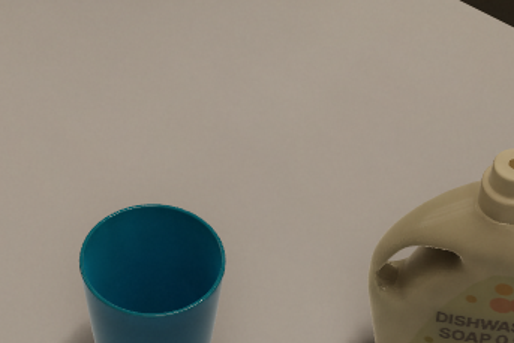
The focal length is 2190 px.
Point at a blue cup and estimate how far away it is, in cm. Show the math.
Pixel: (143, 307)
Opposite edges: (90, 320), (220, 294)
Size in the image = √((220 - 90)² + (320 - 294)²) = 133 px
Actual size ≈ 3.9 cm
Depth = focal length · actual size / size in the image = 2190 · 3.9 / 133 = 64.2 cm
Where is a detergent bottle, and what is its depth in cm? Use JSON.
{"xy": [475, 286], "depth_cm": 60.9}
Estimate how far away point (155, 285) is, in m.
0.65
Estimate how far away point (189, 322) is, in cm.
60.9
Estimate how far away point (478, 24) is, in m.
0.75
